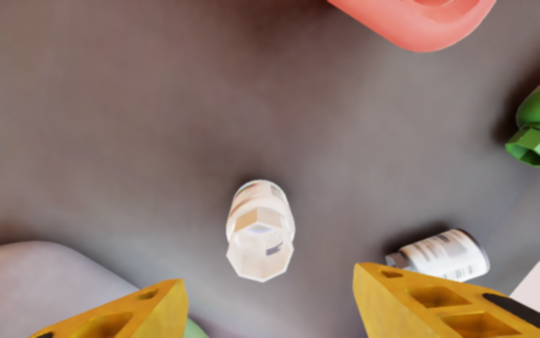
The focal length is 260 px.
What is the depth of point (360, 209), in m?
0.17
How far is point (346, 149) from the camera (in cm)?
16.3
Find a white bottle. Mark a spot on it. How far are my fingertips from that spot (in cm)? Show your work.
Where the fingertips would meet: at (270, 283), depth ≈ 9.1 cm
White bottle: at (259, 247), depth ≈ 15.1 cm
Forward = object depth - fingertip depth = 15.1 - 9.1 = 6.0 cm
Right of the fingertips ≈ -0.6 cm
Down from the fingertips ≈ 0.5 cm
Distance = √(forward² + right² + down²) = √(6.0² + (-0.6)² + 0.5²) = 6.1 cm
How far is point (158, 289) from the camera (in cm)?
7.9
